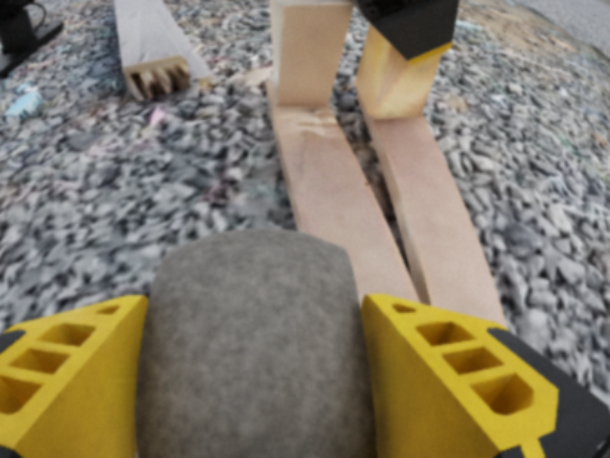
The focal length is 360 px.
Which is nearer to us in this shot, the pale blue foam scrap @ column 31, row 101 or pixel column 444, row 200? pixel column 444, row 200
Which is nearer to us in this shot, the long grey beam @ column 145, row 37 or pixel column 101, row 426? pixel column 101, row 426
Which is nearer to us in this shot, pixel column 173, row 331 or pixel column 3, row 5? pixel column 173, row 331
Which is nearer to us in this shot, pixel column 280, row 317 or pixel column 79, row 122? pixel column 280, row 317
Let me know the depth of pixel column 356, row 397. (in centimetres) Digits only. 8.0
